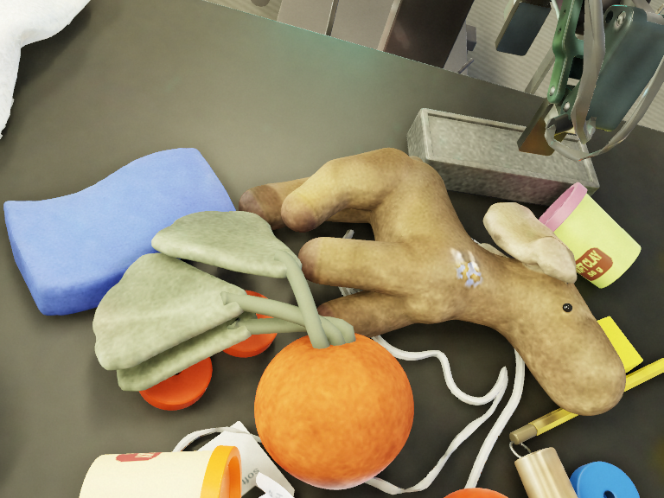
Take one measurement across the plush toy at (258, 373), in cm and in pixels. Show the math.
True size: about 14.7 cm
Edge pixels: (145, 254), (362, 483)
Size in the image = sqrt((362 - 145)^2 + (483 - 254)^2) = 315 px
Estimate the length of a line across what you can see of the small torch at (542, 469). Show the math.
True size: about 2.1 cm
Edge pixels: (521, 478), (561, 462)
Size in the image = sqrt((561 - 521)^2 + (478 - 462)^2) = 43 px
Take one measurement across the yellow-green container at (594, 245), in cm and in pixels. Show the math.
True size: about 4.8 cm
Edge pixels: (567, 218), (623, 273)
Size in the image = sqrt((623 - 567)^2 + (273 - 218)^2) = 78 px
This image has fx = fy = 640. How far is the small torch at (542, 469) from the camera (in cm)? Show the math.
Depth = focal length * true size / size in the image = 640 * 2.1 / 43 = 31.3 cm
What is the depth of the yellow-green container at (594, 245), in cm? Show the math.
Depth = focal length * true size / size in the image = 640 * 4.8 / 78 = 39.4 cm
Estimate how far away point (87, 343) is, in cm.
31.7
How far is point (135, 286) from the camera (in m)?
0.30
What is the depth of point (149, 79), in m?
0.43
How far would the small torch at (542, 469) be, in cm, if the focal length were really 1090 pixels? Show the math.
Depth = focal length * true size / size in the image = 1090 * 2.1 / 43 = 53.2 cm
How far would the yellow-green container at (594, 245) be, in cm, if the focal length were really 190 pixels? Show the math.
Depth = focal length * true size / size in the image = 190 * 4.8 / 78 = 11.7 cm
